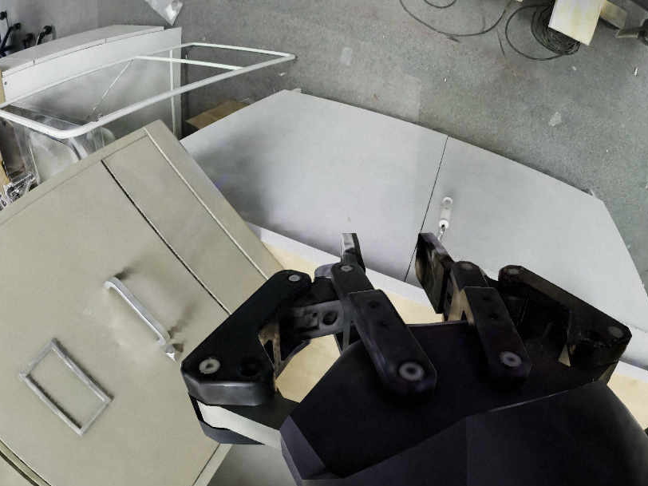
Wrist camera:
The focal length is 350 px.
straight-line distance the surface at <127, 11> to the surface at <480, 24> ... 1.657 meters
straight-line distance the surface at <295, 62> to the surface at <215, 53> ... 0.400 meters
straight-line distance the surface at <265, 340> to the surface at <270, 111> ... 1.004 meters
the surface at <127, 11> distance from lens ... 1.323 meters
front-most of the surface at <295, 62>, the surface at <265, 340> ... the surface at <265, 340>
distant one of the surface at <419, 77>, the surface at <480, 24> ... the surface at <419, 77>
